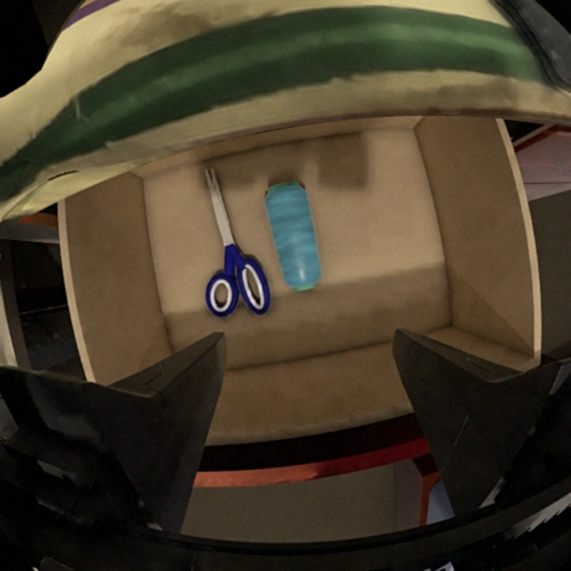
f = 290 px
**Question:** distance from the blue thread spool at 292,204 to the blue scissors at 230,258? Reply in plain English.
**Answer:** From the blue thread spool at 292,204 to the blue scissors at 230,258 it is 100 millimetres.

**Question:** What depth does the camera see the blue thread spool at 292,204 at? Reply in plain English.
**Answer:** From where the picture was taken, the blue thread spool at 292,204 is about 305 millimetres away.

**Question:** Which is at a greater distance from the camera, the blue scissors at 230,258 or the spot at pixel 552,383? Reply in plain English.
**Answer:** Depth comparison of the blue scissors at 230,258 and the spot at pixel 552,383: the farther is the blue scissors at 230,258.

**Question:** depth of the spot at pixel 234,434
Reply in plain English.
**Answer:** Relative to the camera, the spot at pixel 234,434 sits at a depth of 203 millimetres.

